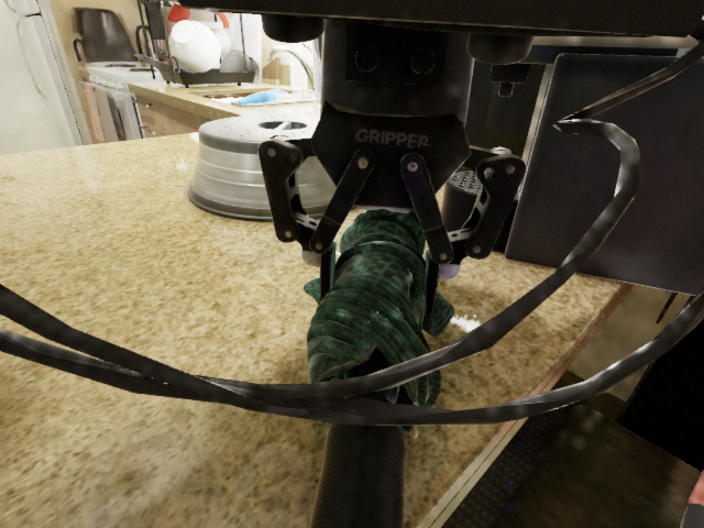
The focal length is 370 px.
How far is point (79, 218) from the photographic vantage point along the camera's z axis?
1.379 ft

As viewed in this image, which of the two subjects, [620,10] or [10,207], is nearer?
[620,10]

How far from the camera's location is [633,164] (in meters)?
0.120

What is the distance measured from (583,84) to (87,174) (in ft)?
2.088

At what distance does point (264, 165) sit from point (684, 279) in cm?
35.2

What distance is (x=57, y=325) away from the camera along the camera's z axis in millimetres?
79

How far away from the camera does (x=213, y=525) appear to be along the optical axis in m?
0.157

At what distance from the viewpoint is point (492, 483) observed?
1031 mm

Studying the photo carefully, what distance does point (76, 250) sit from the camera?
0.357 meters

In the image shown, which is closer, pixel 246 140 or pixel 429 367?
pixel 429 367

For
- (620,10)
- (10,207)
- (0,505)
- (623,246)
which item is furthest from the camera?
(10,207)

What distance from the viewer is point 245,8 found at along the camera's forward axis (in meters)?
0.099

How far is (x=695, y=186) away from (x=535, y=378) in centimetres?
20.1

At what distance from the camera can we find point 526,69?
1.044ft

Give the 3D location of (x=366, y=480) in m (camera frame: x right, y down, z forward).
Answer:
(0.005, 0.073, 0.125)

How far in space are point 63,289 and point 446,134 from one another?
1.034 feet

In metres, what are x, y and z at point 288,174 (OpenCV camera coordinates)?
(-0.035, -0.049, 0.203)
